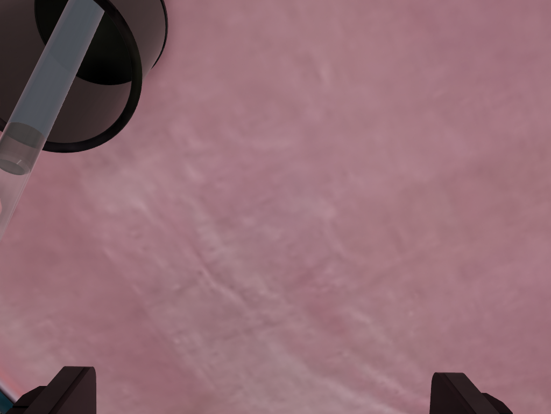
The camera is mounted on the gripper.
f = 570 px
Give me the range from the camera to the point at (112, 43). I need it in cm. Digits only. 36.3
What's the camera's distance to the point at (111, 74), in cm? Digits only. 37.4
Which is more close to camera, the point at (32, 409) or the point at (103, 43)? point at (32, 409)
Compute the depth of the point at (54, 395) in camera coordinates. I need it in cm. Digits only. 12.2
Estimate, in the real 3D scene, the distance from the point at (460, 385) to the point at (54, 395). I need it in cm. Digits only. 9.2
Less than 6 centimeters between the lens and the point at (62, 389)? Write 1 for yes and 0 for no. 0
